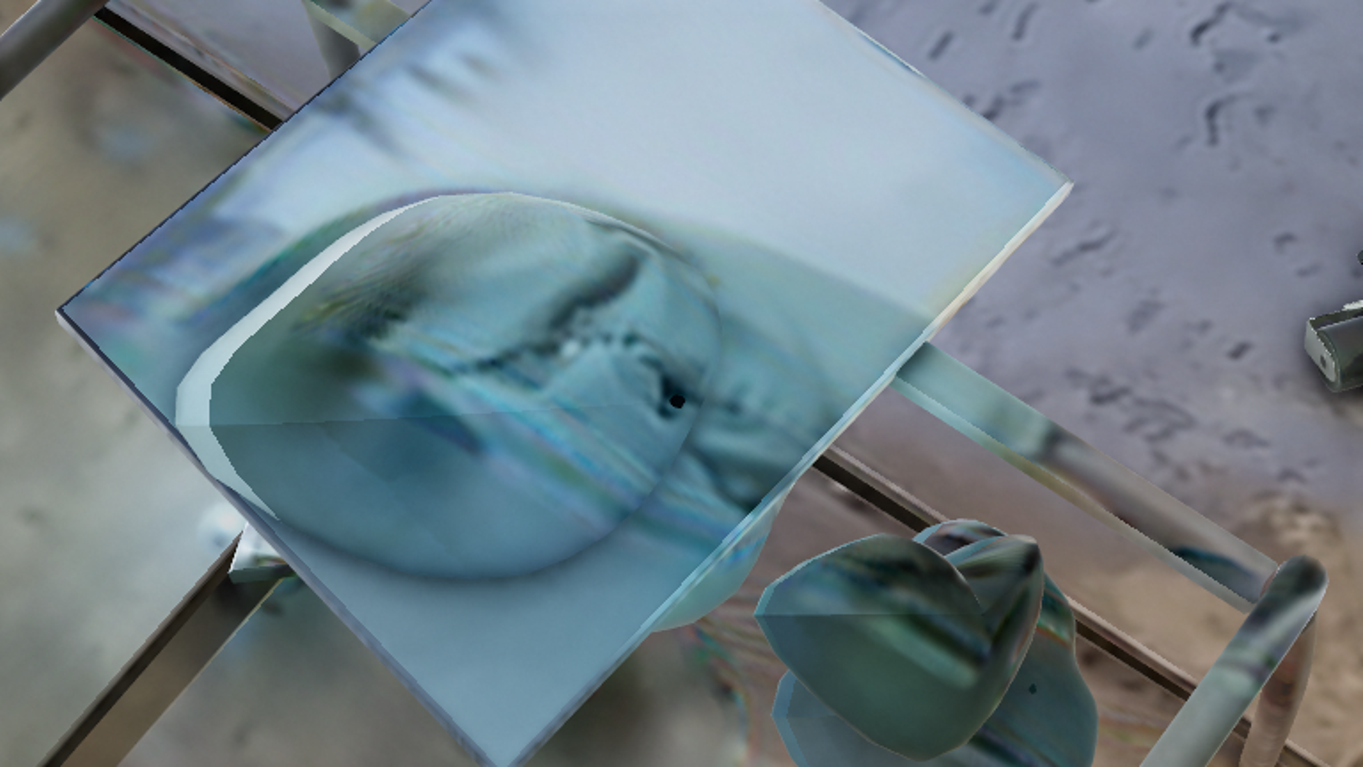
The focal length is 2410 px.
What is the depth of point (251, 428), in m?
0.791
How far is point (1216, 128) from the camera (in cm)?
133.4
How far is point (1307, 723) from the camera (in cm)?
119.4
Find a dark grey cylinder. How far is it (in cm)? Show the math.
Position in the image: (1337, 364)
Endpoints: (1333, 312), (1333, 392)
Span in the image = 392 − 312 = 80 px
Actual span ≈ 4.3 cm
Distance = focal length × actual span / span in the image = 2410 × 4.3 / 80 = 129.5 cm
